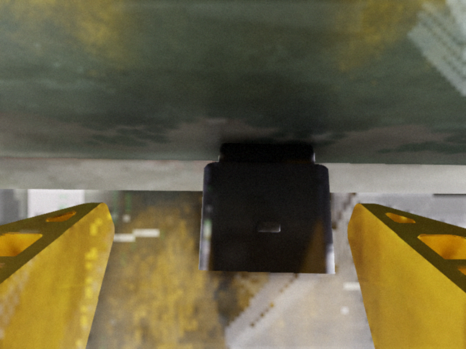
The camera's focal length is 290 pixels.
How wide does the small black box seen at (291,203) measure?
0.047 m
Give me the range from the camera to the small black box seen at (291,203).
0.107 m
